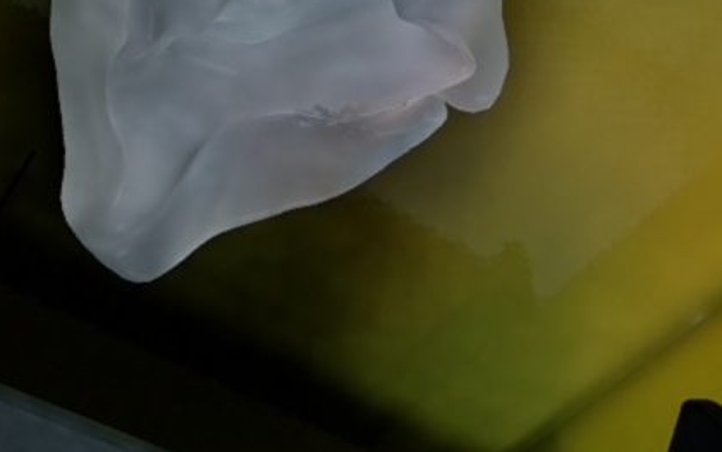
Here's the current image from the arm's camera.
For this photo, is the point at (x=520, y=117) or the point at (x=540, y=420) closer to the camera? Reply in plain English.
The point at (x=520, y=117) is in front.
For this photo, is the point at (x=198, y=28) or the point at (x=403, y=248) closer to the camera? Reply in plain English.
The point at (x=198, y=28) is in front.
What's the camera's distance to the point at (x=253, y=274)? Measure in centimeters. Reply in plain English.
Approximately 22.2 centimetres.
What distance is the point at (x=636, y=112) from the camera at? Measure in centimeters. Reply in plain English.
The camera is 20.0 centimetres from the point at (x=636, y=112).
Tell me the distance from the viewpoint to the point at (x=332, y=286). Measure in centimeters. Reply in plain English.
About 22.6 centimetres.
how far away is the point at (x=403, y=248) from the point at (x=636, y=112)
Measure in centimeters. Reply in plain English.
~5.3 centimetres
